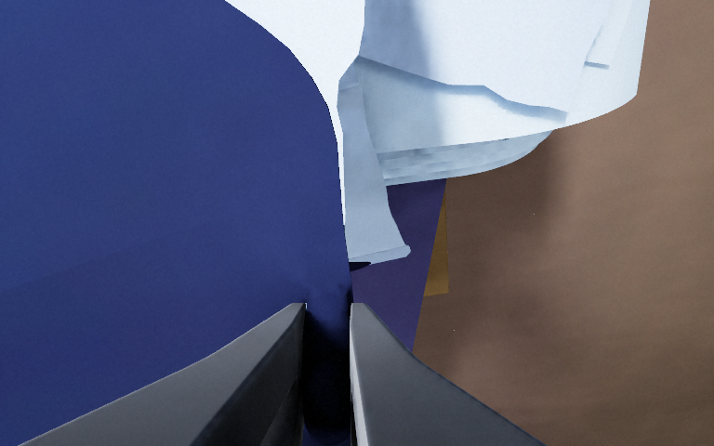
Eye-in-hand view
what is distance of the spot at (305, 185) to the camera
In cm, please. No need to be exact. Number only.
9
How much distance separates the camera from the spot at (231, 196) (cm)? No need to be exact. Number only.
9
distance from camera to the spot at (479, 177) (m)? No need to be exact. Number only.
1.17
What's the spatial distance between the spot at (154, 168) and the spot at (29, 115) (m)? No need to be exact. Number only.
0.03
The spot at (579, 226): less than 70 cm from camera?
no
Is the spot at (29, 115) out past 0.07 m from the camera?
yes
